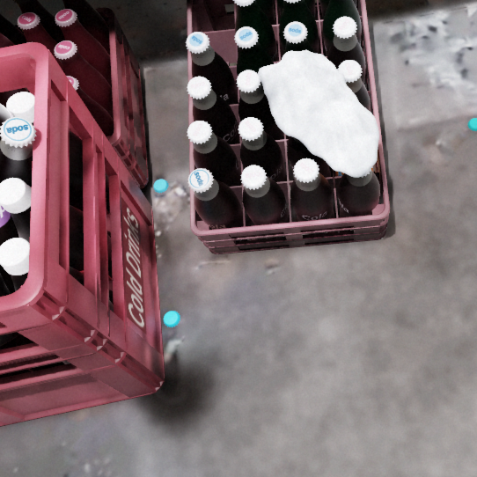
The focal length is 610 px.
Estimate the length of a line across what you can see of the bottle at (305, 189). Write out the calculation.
Physical size: about 5.1 cm
Opposite edges: (290, 191), (330, 187)
Size in the image = sqrt((330 - 290)^2 + (191 - 187)^2) = 40 px
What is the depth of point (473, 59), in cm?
102.2
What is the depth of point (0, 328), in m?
0.53
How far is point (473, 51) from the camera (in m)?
1.03
